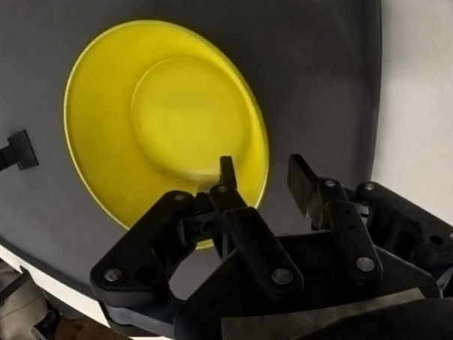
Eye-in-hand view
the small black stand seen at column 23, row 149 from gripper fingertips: 38.5 cm.
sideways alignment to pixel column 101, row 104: 12.6 cm to the left.
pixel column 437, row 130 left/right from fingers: 14.7 cm to the right.
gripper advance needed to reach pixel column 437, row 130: 1.3 cm.
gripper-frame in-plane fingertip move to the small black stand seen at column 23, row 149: 31.4 cm to the left; 6.7 cm down.
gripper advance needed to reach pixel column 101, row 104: 9.5 cm.
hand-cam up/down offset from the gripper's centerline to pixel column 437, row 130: 2.2 cm up.
